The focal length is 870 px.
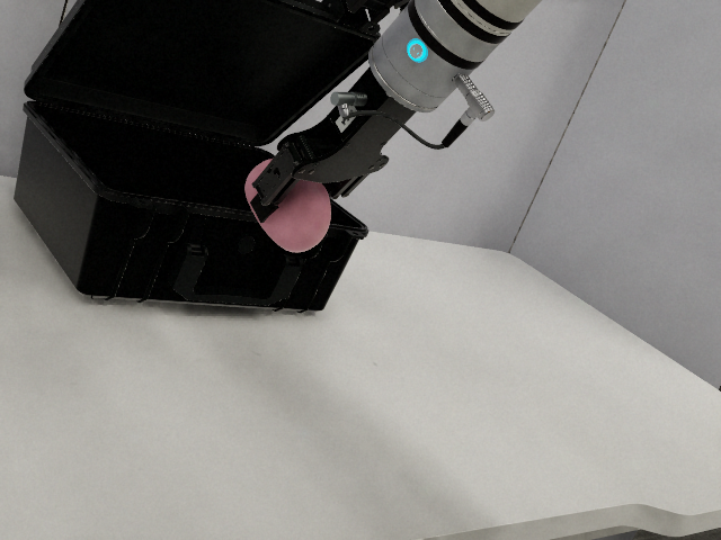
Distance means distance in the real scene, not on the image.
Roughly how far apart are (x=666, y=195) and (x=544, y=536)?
28.58 inches

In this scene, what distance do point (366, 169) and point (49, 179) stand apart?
29.9 cm

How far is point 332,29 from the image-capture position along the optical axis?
85.1 centimetres

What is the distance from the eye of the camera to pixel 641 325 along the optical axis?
1.273 m

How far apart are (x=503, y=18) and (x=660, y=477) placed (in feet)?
1.657

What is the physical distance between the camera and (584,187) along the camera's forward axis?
1357 millimetres

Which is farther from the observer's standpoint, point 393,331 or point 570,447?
point 393,331

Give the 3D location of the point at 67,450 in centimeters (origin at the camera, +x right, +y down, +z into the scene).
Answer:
(-17.5, 10.8, 51.9)

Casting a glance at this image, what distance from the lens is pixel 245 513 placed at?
20.78 inches

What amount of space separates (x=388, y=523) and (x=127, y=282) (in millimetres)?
295

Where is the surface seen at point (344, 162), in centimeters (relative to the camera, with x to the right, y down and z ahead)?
(-1.1, -7.4, 60.1)

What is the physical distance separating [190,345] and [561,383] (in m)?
0.437

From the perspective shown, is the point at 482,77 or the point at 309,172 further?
the point at 482,77

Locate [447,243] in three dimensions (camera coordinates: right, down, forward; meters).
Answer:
(0.133, -0.040, 1.331)

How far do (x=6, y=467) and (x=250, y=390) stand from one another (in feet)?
0.715

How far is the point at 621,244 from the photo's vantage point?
1305mm

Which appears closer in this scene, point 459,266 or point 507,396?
point 507,396

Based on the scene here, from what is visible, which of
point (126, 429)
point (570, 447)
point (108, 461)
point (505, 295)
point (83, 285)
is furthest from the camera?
point (505, 295)

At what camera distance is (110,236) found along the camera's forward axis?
0.682 m

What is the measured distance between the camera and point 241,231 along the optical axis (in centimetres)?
75.0

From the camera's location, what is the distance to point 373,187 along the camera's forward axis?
1.206 meters

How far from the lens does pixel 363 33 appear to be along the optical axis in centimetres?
82.7

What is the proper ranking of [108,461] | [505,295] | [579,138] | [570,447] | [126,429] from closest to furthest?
1. [108,461]
2. [126,429]
3. [570,447]
4. [505,295]
5. [579,138]
